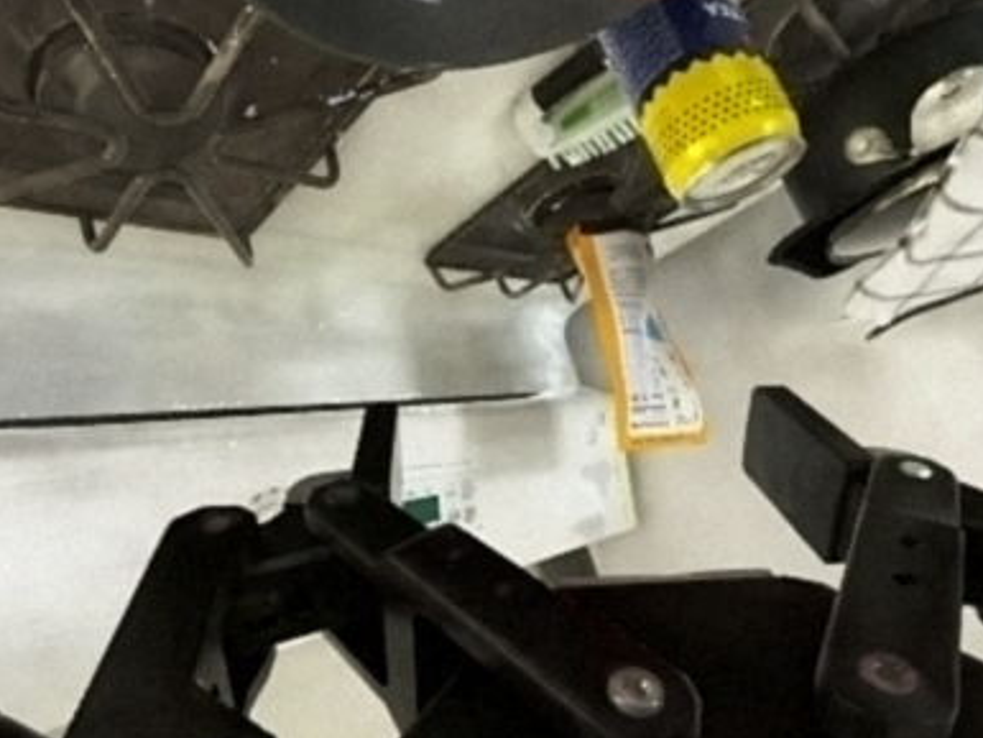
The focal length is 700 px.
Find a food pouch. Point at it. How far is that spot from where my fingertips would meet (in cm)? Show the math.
Where the fingertips would meet: pixel (564, 416), depth ≈ 16.9 cm
Food pouch: pixel (626, 271), depth ≈ 54.8 cm
Ahead = object depth - fingertip depth = 54.8 - 16.9 = 37.9 cm
Right of the fingertips ≈ 11.6 cm
Down from the fingertips ≈ -9.4 cm
Distance = √(ahead² + right² + down²) = √(37.9² + 11.6² + (-9.4)²) = 40.7 cm
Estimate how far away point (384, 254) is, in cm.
58.8
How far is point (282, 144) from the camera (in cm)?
43.3
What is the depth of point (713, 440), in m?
0.76
